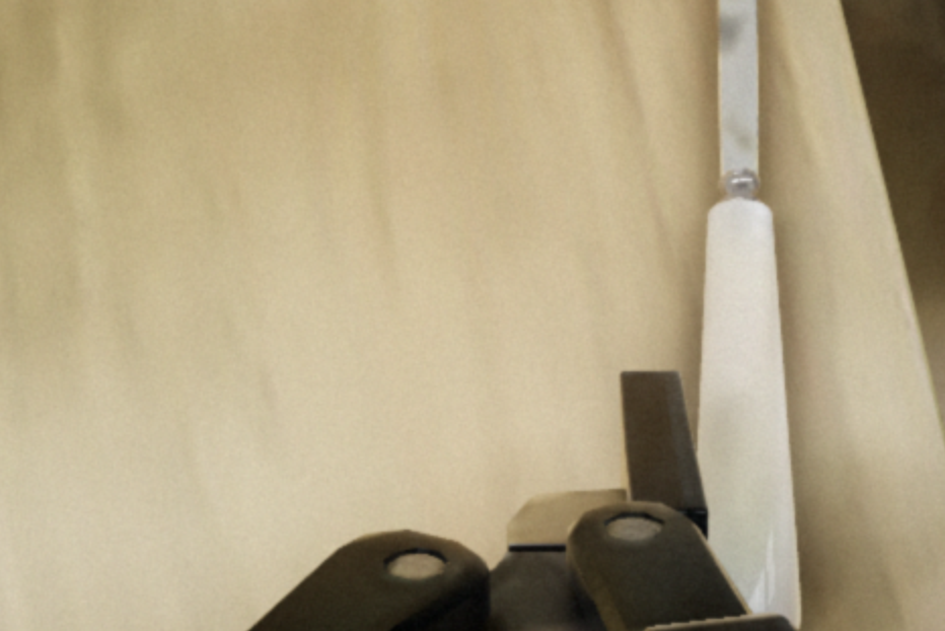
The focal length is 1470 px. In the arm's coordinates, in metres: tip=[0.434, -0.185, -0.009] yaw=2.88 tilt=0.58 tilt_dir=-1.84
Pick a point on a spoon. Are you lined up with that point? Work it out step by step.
Spoon: at (735, 293)
Going straight down, the gripper lands at: (800, 469)
Offset right in the picture ≈ -0.009 m
Offset up in the picture ≈ 0.021 m
Picture right, in the arm's axes = (cos(yaw), sin(yaw)) = (cos(2.88), sin(2.88)) = (-0.966, 0.259)
Picture up, in the arm's axes = (-sin(yaw), cos(yaw)) = (-0.259, -0.966)
Move = offset right * picture right + offset up * picture up = -0.009 * (-0.966, 0.259) + 0.021 * (-0.259, -0.966) = (0.003, -0.023) m
New position = tip + move = (0.434, -0.185) + (0.003, -0.023) = (0.437, -0.208) m
Length of the move = sqrt(0.003^2 + (-0.023)^2) = 0.023 m
Lined up (within 0.02 m)? 0.023 >= 0.02, so no
